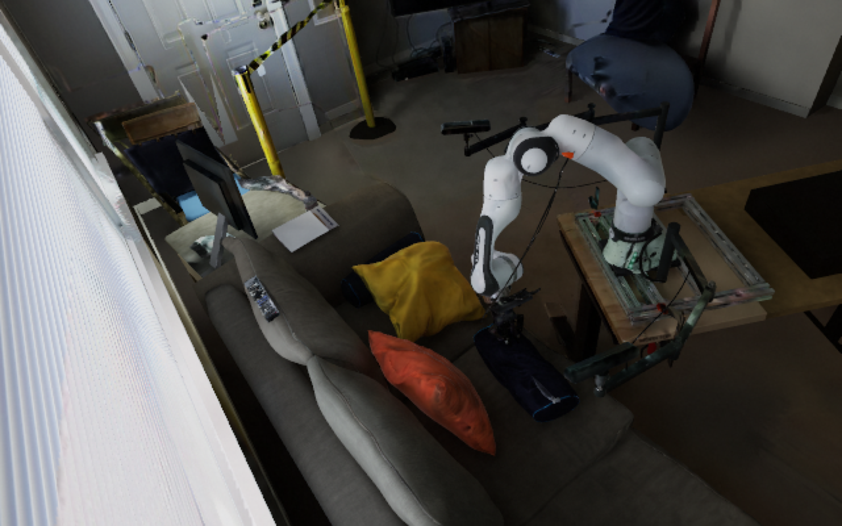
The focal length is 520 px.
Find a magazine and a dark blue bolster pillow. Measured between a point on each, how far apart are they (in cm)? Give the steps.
Magazine: at (286, 232), depth ≈ 214.5 cm
Dark blue bolster pillow: at (544, 393), depth ≈ 162.6 cm
Gap across the image ≈ 108.2 cm
Depth gap = 214.5 - 162.6 = 51.9 cm
Total distance = √(gap across the image² + depth gap²) = √(108.2² + 51.9²) = 120.0 cm
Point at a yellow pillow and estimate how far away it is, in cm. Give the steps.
Position in the image: (405, 293)
Opposite edges: (379, 306), (463, 275)
Apparent size = √((463 - 379)² + (306 - 275)²) = 90 px
Physical size ≈ 35.6 cm
Distance = focal length · physical size / apparent size = 520 · 35.6 / 90 = 205.7 cm
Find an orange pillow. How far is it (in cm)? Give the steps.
Position in the image: (465, 409)
Opposite edges: (368, 332), (493, 432)
Apparent size = √((493 - 368)² + (432 - 332)²) = 160 px
Physical size ≈ 50.1 cm
Distance = focal length · physical size / apparent size = 520 · 50.1 / 160 = 162.8 cm
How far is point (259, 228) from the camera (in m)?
2.48
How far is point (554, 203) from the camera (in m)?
3.32
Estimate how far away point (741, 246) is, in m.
1.73
